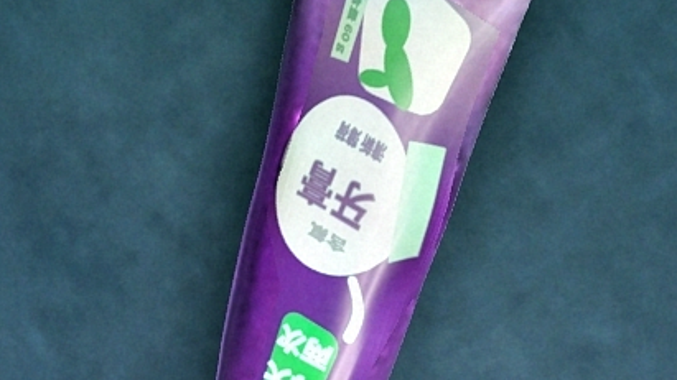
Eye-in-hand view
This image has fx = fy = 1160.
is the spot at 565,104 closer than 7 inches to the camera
No.
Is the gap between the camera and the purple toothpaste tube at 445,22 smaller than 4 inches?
No.
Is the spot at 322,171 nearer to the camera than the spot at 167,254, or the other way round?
The spot at 322,171.
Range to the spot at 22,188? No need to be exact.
11 inches.
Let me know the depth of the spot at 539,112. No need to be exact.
10 inches.
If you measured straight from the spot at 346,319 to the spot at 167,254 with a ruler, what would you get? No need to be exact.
2 inches.
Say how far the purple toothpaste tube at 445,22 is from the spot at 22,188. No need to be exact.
4 inches.
